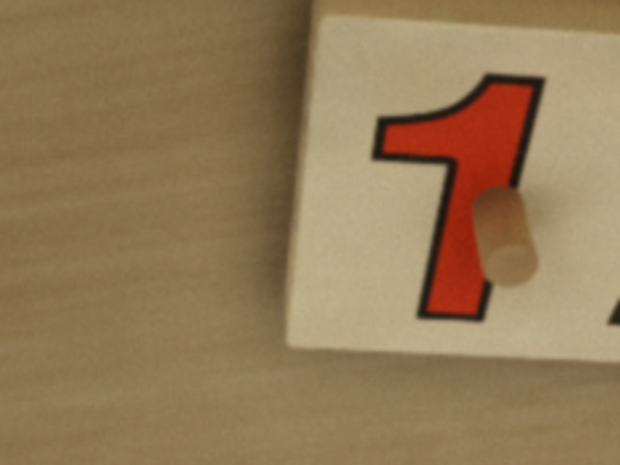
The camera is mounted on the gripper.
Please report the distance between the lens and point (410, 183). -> 159 millimeters
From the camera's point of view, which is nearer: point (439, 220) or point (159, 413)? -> Point (439, 220)
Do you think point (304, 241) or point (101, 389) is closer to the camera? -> Point (304, 241)
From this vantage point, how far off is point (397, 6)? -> 147 millimeters
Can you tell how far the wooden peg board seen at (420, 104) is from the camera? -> 151 millimeters
